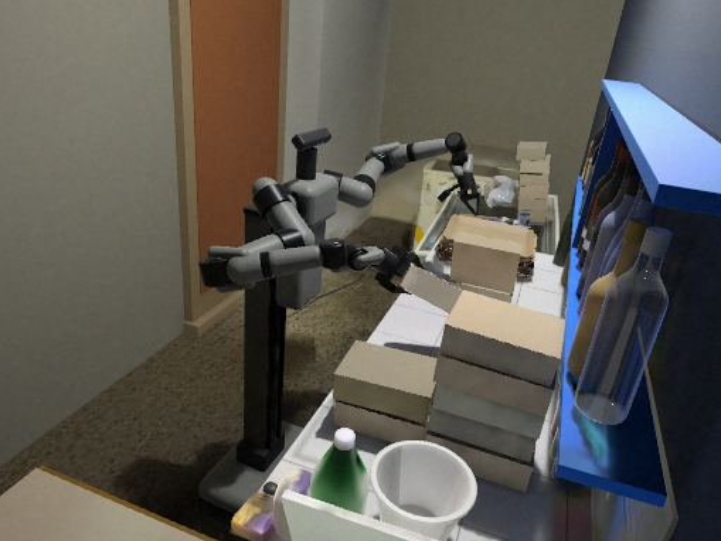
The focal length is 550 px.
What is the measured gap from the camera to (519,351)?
102.8 cm

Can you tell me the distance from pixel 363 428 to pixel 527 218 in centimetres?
200.2

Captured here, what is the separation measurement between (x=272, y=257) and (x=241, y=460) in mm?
1149

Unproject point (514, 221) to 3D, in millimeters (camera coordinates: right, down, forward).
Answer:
(824, -261, 2917)

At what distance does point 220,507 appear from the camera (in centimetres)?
202.1

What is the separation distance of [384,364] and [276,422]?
38.74 inches

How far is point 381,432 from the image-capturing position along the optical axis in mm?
1244

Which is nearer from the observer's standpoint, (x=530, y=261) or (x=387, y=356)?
(x=387, y=356)

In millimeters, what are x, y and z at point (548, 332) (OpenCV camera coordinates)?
(373, 122, 1082)

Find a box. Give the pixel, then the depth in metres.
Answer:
(513, 329), 1.076 metres

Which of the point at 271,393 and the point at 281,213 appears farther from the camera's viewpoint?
the point at 271,393

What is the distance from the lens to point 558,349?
102.9 centimetres

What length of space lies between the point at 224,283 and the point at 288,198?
0.340 m

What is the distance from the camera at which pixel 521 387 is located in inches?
41.24

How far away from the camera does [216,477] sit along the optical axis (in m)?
2.036

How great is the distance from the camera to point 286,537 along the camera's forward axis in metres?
0.957

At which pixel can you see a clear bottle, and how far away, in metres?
[621,368], 0.751 metres

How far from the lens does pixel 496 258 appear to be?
71.30 inches

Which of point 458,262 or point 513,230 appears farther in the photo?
point 513,230
